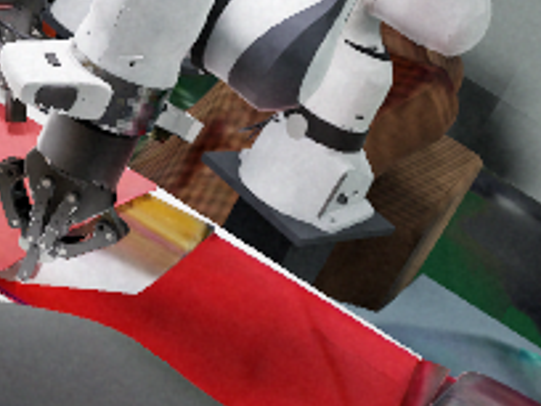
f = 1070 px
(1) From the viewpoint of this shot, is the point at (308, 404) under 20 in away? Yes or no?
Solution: no
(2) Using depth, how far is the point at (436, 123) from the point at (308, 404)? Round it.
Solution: Approximately 44 in.
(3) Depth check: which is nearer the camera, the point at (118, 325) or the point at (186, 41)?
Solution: The point at (186, 41) is closer to the camera.
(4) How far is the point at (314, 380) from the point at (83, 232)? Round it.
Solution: 11 in or so.
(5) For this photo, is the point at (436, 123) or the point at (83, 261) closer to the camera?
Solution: the point at (83, 261)
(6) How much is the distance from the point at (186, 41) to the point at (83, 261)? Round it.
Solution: approx 13 in
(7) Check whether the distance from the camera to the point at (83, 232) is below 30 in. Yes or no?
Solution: no
